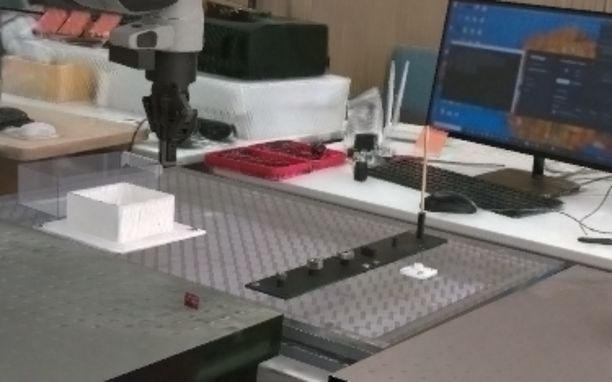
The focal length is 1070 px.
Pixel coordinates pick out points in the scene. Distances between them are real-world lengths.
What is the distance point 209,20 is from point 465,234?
1.061 meters

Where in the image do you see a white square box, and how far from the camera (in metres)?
[123,221], 1.513 metres

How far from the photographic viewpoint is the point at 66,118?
8.374ft

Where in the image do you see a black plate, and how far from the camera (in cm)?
(299, 283), 139.2 cm

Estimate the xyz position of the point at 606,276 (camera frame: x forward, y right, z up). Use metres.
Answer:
(1.523, 0.436, -0.125)

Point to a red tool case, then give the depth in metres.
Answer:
(284,160), 2.379 metres

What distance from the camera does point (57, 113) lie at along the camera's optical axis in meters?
2.607

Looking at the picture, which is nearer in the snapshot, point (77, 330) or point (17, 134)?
point (77, 330)

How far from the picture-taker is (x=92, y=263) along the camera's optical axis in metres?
1.364

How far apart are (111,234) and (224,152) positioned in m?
0.879

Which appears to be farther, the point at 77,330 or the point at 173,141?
the point at 173,141

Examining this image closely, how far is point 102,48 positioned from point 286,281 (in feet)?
5.942

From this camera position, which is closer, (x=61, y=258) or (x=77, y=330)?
(x=77, y=330)

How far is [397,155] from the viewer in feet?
8.325

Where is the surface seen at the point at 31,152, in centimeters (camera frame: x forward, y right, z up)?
(221.3, -54.7, 7.7)

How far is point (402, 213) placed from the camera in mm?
2070

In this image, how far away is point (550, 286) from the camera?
4.788 feet

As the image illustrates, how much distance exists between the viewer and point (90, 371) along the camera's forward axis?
104.7 centimetres

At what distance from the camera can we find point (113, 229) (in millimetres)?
1515

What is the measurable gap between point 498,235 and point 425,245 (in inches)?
15.49
